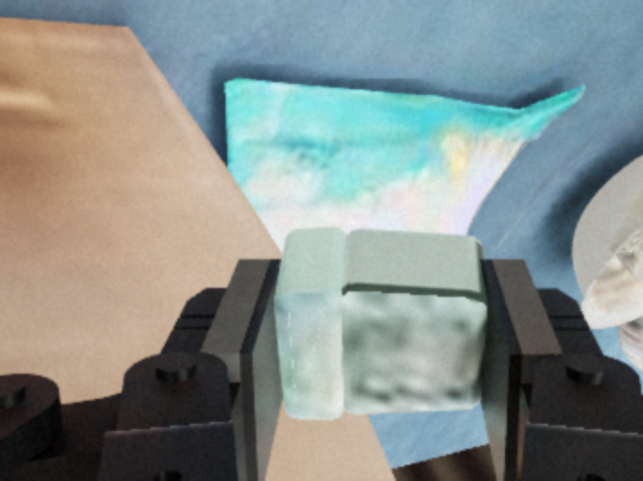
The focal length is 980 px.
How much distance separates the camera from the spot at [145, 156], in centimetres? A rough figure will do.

approx. 25 cm

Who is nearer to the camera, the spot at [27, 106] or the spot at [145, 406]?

the spot at [145, 406]

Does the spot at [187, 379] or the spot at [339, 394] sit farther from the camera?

the spot at [339, 394]

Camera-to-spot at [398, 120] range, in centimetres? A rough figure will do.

approx. 36 cm

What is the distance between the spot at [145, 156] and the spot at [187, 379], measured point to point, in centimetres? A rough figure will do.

approx. 14 cm

